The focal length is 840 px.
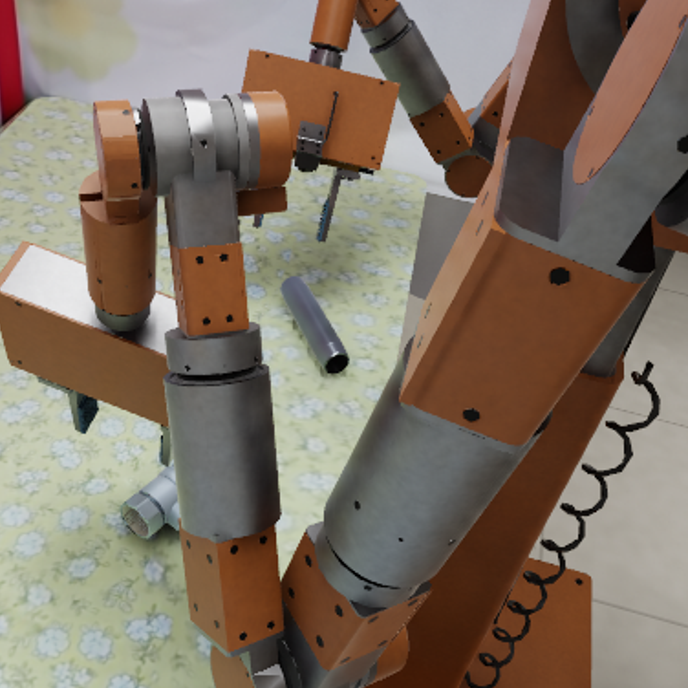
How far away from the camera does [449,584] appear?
0.896 m

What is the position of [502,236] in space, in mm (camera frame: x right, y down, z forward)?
(50, -33, 276)

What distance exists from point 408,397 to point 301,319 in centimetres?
61.5

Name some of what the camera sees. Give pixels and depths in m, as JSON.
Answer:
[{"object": "silver steel pipe", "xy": [299, 293], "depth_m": 0.953}]

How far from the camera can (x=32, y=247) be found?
0.528m

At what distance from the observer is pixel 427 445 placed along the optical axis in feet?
1.112

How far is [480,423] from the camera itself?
32.4 centimetres

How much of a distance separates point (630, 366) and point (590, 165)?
209.4 centimetres

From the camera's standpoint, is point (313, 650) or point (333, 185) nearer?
point (313, 650)

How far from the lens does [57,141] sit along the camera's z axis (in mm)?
1193

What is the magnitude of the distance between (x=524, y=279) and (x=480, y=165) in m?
0.804

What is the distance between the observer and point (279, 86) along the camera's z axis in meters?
0.885

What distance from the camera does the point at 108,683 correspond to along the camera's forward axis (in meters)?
0.593

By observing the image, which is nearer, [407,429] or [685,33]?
[685,33]

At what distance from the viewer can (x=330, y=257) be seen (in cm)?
107.7

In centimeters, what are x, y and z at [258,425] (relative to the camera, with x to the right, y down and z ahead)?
(-4.5, 4.3, 43.6)

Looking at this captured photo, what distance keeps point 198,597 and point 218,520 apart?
6.4 centimetres

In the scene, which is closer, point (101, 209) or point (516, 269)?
point (516, 269)
